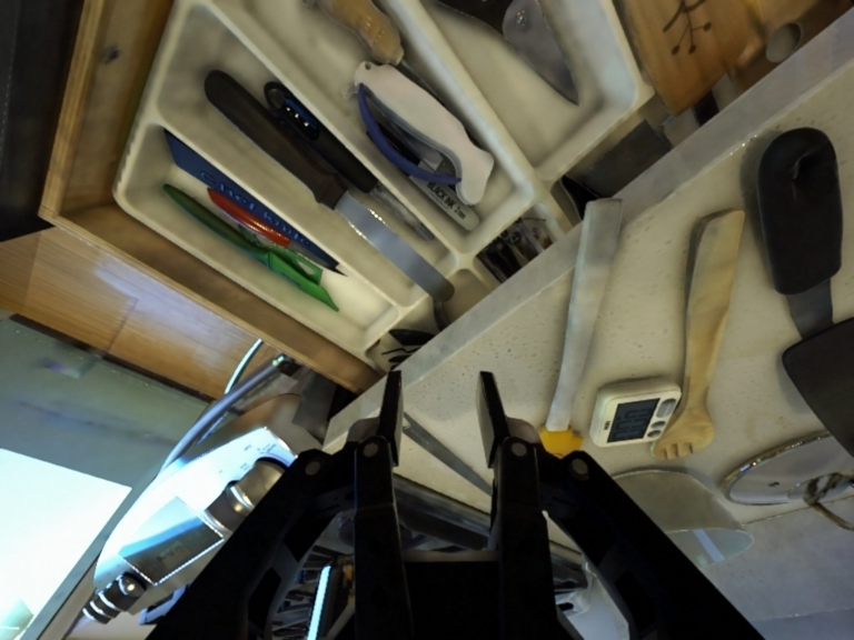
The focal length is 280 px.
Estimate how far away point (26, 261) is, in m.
1.102
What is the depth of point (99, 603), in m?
0.507
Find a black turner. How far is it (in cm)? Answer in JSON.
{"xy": [825, 347], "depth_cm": 21.8}
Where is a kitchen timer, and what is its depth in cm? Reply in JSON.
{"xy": [627, 420], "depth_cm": 25.5}
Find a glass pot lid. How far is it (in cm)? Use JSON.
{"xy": [794, 466], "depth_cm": 31.5}
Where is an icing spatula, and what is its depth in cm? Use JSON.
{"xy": [226, 102], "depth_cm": 23.5}
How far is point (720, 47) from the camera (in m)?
0.199
